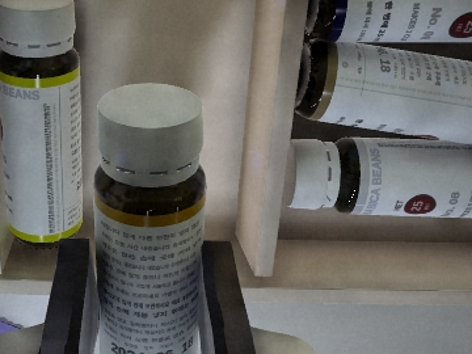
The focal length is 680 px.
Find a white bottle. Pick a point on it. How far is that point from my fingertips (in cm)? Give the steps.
Where the fingertips would meet: at (149, 274), depth ≈ 15.5 cm
White bottle: at (37, 164), depth ≈ 19.8 cm
Forward = object depth − fingertip depth = 19.8 − 15.5 = 4.3 cm
Right of the fingertips ≈ -3.3 cm
Down from the fingertips ≈ -2.4 cm
Distance = √(forward² + right² + down²) = √(4.3² + (-3.3)² + (-2.4)²) = 5.9 cm
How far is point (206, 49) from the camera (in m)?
0.21
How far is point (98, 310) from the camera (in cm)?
14.4
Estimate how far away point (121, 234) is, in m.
0.14
